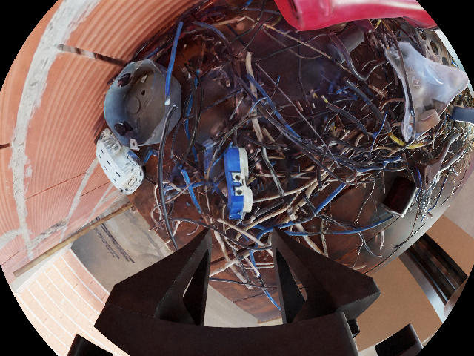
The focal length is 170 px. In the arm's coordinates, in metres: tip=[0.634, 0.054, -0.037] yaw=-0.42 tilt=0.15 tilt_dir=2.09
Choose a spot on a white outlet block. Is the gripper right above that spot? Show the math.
White outlet block: at (112, 154)
Spot straight below the gripper: (247, 197)
Error right in the picture ≈ -0.171 m
Error up in the picture ≈ 0.046 m
Picture right, in the arm's axes = (cos(yaw), sin(yaw)) = (cos(-0.42), sin(-0.42)) = (0.913, -0.408)
Picture up, in the arm's axes = (-sin(yaw), cos(yaw)) = (0.408, 0.913)
Move = error right × picture right + error up × picture up = -0.171 × (0.913, -0.408) + 0.046 × (0.408, 0.913) = (-0.137, 0.112) m
Goal = tip + move = (0.634, 0.054) + (-0.137, 0.112) = (0.497, 0.166) m
Length of the move = √((-0.137)² + 0.112²) = 0.177 m
Lined up (within 0.02 m)? 0.177 ≥ 0.02, so no
